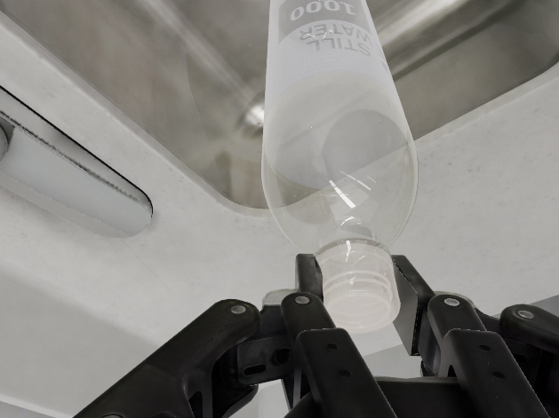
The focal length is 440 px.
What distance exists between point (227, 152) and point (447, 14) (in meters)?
0.221

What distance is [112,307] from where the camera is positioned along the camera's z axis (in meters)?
0.439

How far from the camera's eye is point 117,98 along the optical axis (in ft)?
0.986

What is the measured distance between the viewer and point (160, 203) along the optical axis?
0.332 meters

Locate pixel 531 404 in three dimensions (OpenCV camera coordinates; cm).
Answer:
(4.6, 3.6, 8.0)

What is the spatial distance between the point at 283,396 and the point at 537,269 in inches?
14.62

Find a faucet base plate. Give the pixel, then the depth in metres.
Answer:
[41, 155], 0.273 metres

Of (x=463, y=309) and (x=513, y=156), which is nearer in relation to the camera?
(x=463, y=309)

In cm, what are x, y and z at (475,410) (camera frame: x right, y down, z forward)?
(3.7, 3.8, 8.2)

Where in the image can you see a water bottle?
[340, 70]

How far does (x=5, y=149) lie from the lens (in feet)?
0.866

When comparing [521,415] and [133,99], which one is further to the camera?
[133,99]

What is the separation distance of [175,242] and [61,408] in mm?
174

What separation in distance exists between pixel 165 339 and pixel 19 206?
22.6 centimetres

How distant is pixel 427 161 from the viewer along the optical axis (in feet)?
0.999

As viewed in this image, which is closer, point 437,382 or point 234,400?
point 437,382

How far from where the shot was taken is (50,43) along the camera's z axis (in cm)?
27.0

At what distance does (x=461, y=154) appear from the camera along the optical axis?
0.300m

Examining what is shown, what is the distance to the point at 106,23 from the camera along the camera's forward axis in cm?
33.1
